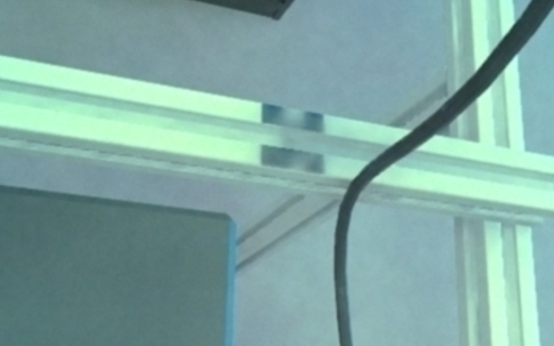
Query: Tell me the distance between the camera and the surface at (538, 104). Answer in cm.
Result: 110.0
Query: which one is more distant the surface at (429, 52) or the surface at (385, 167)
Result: surface at (429, 52)
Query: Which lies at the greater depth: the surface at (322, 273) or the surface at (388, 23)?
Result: surface at (388, 23)
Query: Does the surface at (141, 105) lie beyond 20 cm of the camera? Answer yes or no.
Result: yes
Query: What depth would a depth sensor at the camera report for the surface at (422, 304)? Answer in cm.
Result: 94.4
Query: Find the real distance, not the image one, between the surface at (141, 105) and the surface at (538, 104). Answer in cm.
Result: 94.3
